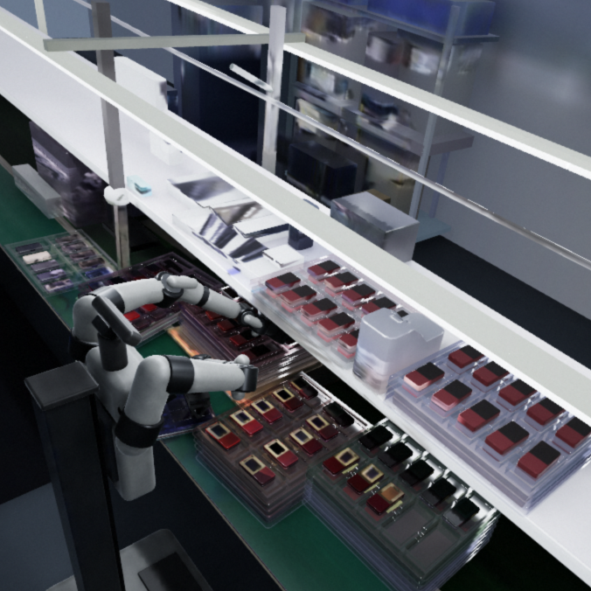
1. How far back from the lens is the clear plastic tray seen at (282, 476)? Reply in plain English.
About 1.68 meters from the camera.
2. Distance, the point at (265, 587) to the clear plastic tray seen at (282, 476)? Reply in plain English.
approx 0.89 meters
3. How much extra distance from the camera does the point at (19, 546) have compared with the point at (92, 392)? Reply in plain English.
My estimate is 0.98 meters.
4. Could you estimate how far the point at (498, 373) is from the camera? Reply in plain English.
I'd say 1.52 meters.
5. Need the farther of the point at (112, 270) and the point at (45, 565) from the camera. Reply in plain English.
It would be the point at (112, 270).
6. Is the point at (102, 566) more than 0.9 meters from where the picture was taken?
yes
